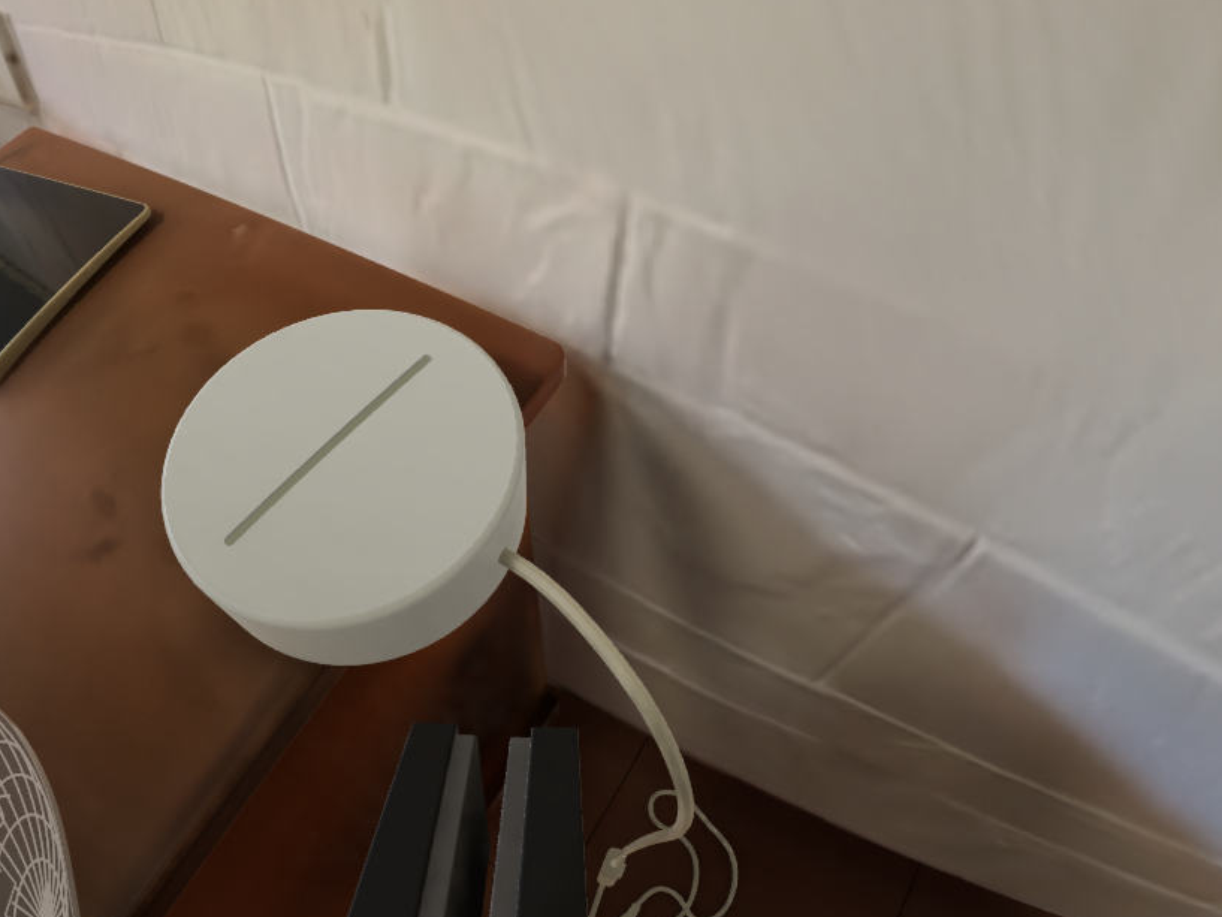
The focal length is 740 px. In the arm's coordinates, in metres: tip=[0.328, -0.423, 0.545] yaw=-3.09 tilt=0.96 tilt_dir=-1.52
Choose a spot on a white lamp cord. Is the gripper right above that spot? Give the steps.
White lamp cord: at (648, 708)
Where the gripper would land: (562, 881)
Error right in the picture ≈ 0.031 m
Error up in the picture ≈ 0.032 m
Picture right, in the arm's axes = (cos(yaw), sin(yaw)) = (cos(-3.09), sin(-3.09)) = (-0.999, -0.052)
Picture up, in the arm's axes = (-sin(yaw), cos(yaw)) = (0.052, -0.999)
Move = error right × picture right + error up × picture up = 0.031 × (-0.999, -0.052) + 0.032 × (0.052, -0.999) = (-0.029, -0.034) m
Target = tip + move = (0.328, -0.423) + (-0.029, -0.034) = (0.299, -0.457) m
Length of the move = √((-0.029)² + (-0.034)²) = 0.045 m
Lined up (within 0.02 m)? 0.045 ≥ 0.02, so no
